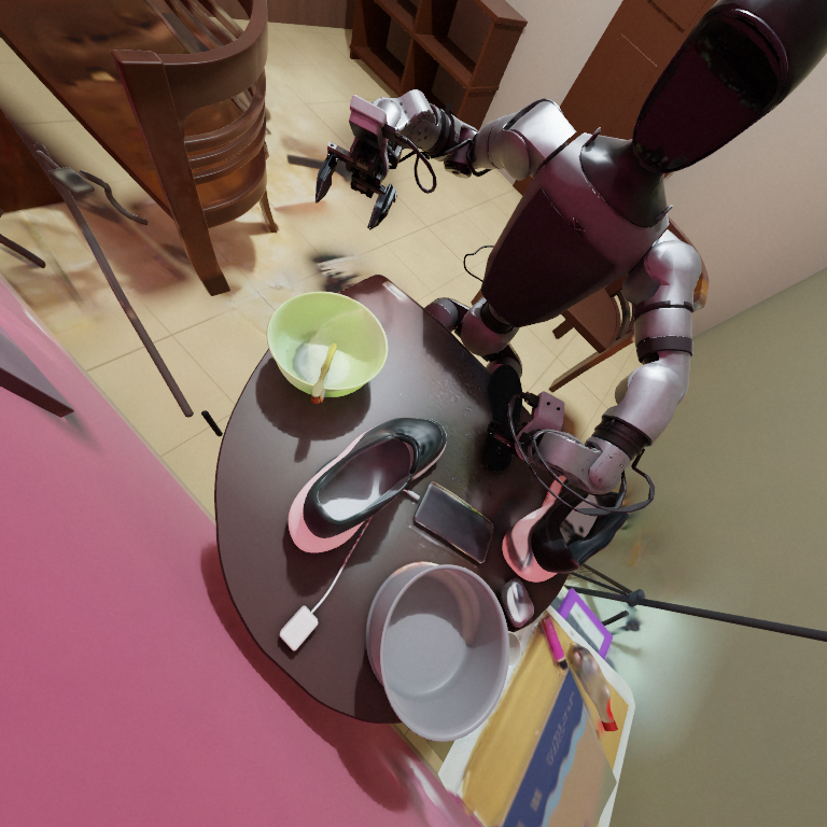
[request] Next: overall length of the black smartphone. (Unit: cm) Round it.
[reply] 14
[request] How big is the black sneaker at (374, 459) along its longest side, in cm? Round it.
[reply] 27
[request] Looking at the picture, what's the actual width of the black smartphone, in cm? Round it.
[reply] 8
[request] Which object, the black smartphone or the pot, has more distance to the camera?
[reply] black smartphone
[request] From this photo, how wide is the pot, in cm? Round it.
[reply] 19
